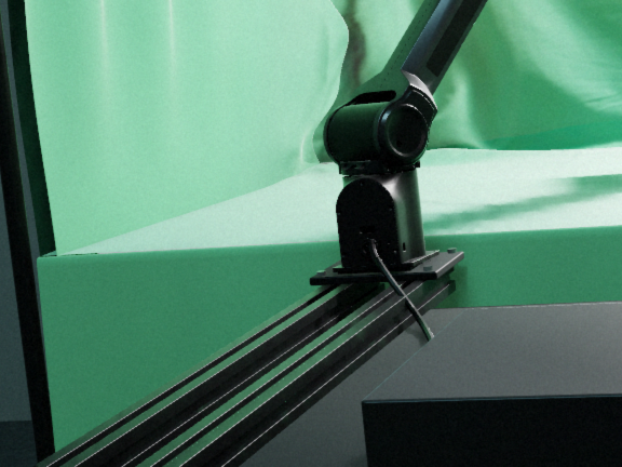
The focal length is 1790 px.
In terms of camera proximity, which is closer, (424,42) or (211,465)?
(211,465)

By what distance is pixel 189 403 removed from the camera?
4.242ft

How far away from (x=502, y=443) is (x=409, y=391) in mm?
65

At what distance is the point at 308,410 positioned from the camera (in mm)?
1300

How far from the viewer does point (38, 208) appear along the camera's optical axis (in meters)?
1.93

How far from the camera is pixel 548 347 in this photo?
109.8 cm

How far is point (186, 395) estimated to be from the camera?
4.226ft

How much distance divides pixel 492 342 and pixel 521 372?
0.305 feet

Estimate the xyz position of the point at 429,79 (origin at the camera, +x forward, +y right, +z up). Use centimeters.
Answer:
(172.3, 11.4, 14.8)

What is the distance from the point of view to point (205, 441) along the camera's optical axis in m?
1.14

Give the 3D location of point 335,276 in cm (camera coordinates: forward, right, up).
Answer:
(167.9, 2.3, -4.0)

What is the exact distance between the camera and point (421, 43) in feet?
5.65

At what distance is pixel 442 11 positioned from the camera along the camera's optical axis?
1.74m

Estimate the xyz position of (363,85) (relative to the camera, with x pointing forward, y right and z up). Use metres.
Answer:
(1.743, 0.051, 0.143)

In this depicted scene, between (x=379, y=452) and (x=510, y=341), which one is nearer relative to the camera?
(x=379, y=452)

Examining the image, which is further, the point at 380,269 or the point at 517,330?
the point at 380,269

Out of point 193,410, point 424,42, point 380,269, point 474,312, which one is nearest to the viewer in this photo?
point 474,312

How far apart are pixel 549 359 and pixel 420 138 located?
64.1cm

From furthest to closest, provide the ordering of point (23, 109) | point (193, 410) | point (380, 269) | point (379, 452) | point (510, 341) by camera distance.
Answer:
point (23, 109) → point (380, 269) → point (193, 410) → point (510, 341) → point (379, 452)

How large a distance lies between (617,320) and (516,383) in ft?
0.55

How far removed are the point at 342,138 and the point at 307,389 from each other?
42.7 centimetres

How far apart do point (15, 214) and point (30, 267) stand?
2.34 inches

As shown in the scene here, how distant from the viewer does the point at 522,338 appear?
3.713ft
